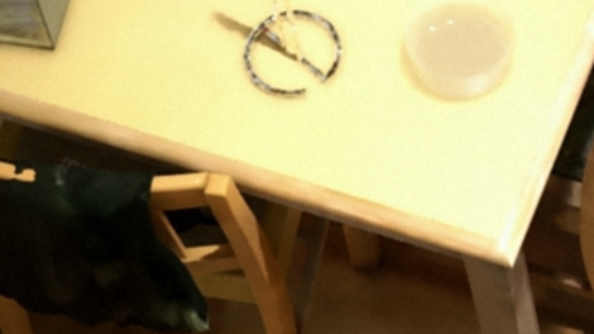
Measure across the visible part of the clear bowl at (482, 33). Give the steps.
Real span: about 14.9 cm
Edge pixels: (404, 41), (514, 41)
Span in the image = 514 - 404 = 110 px
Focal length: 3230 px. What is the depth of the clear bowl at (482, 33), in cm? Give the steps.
Depth = focal length * real span / span in the image = 3230 * 14.9 / 110 = 437.5 cm
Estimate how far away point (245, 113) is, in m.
4.421
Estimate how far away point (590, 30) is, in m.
4.442
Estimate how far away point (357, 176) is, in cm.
435.5
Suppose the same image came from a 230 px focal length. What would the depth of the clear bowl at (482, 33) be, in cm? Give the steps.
Depth = focal length * real span / span in the image = 230 * 14.9 / 110 = 31.2 cm
